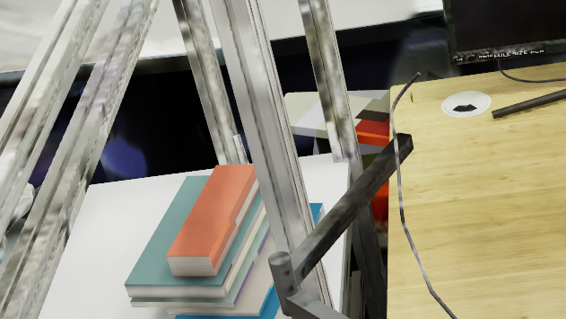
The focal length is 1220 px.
Q: Compute the depth of the book at pixel (242, 281) in camera coordinates. Round it.
A: roughly 1.9 m
Q: At what distance from the camera does the spot at (521, 182) appear? Round it.
A: roughly 2.0 m
Q: Camera distance of the spot at (256, 243)? Round it.
A: roughly 1.9 m
Q: Depth estimate for the spot at (4, 74), please. Round it.
A: roughly 2.8 m
Q: How far does the camera sit from the spot at (541, 164)? Round it.
A: roughly 2.0 m
Q: Tell me the distance from the viewpoint to the spot at (152, 287). Round it.
A: roughly 1.9 m
Q: How far from the camera would you say the spot at (462, 118) is? Round it.
A: roughly 2.2 m
Q: What is the distance between the camera and the spot at (246, 253)? Round it.
A: roughly 1.9 m
